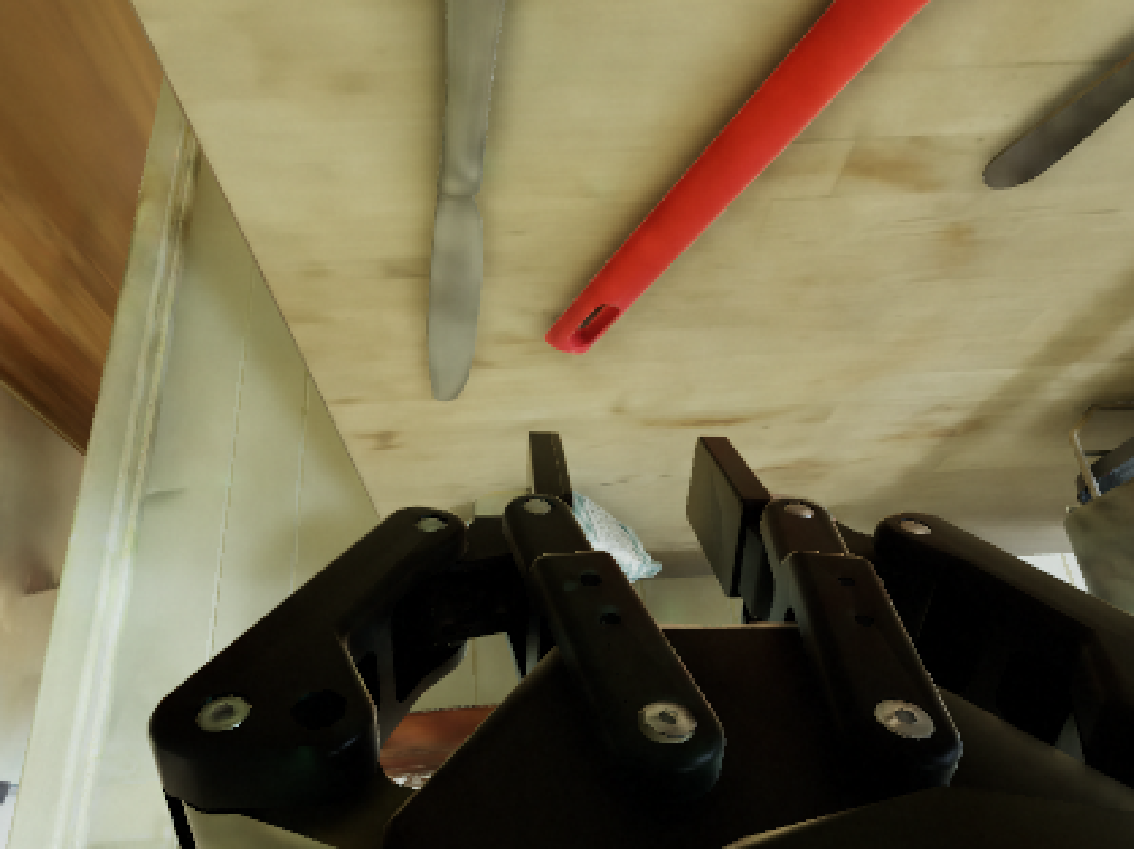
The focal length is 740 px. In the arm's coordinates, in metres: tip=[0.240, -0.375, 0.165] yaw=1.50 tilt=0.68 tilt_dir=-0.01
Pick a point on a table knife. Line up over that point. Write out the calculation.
Table knife: pixel (470, 44)
Spot straight below the gripper: (581, 116)
Error right in the picture ≈ -0.033 m
Error up in the picture ≈ 0.026 m
Picture right, in the arm's axes = (cos(yaw), sin(yaw)) = (cos(1.50), sin(1.50)) = (0.071, 0.997)
Picture up, in the arm's axes = (-sin(yaw), cos(yaw)) = (-0.997, 0.071)
Move = error right * picture right + error up * picture up = -0.033 * (0.071, 0.997) + 0.026 * (-0.997, 0.071) = (-0.028, -0.031) m
New position = tip + move = (0.240, -0.375) + (-0.028, -0.031) = (0.212, -0.406) m
Length of the move = sqrt((-0.028)^2 + (-0.031)^2) = 0.042 m
Lined up to begin with (within 0.02 m)? 0.042 >= 0.02, so no
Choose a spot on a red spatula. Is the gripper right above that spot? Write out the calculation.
Red spatula: pixel (622, 280)
Spot straight below the gripper: (581, 116)
Error right in the picture ≈ 0.021 m
Error up in the picture ≈ -0.061 m
Picture right, in the arm's axes = (cos(yaw), sin(yaw)) = (cos(1.50), sin(1.50)) = (0.071, 0.997)
Picture up, in the arm's axes = (-sin(yaw), cos(yaw)) = (-0.997, 0.071)
Move = error right * picture right + error up * picture up = 0.021 * (0.071, 0.997) + (-0.061) * (-0.997, 0.071) = (0.062, 0.017) m
New position = tip + move = (0.240, -0.375) + (0.062, 0.017) = (0.302, -0.358) m
Length of the move = sqrt(0.062^2 + 0.017^2) = 0.064 m
Lined up (within 0.02 m)? 0.064 >= 0.02, so no
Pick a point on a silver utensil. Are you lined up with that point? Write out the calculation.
Silver utensil: pixel (1062, 134)
Spot straight below the gripper: (581, 116)
Error right in the picture ≈ 0.151 m
Error up in the picture ≈ 0.001 m
Picture right, in the arm's axes = (cos(yaw), sin(yaw)) = (cos(1.50), sin(1.50)) = (0.071, 0.997)
Picture up, in the arm's axes = (-sin(yaw), cos(yaw)) = (-0.997, 0.071)
Move = error right * picture right + error up * picture up = 0.151 * (0.071, 0.997) + 0.001 * (-0.997, 0.071) = (0.010, 0.151) m
New position = tip + move = (0.240, -0.375) + (0.010, 0.151) = (0.250, -0.224) m
Length of the move = sqrt(0.010^2 + 0.151^2) = 0.151 m
Lined up (within 0.02 m)? 0.151 >= 0.02, so no
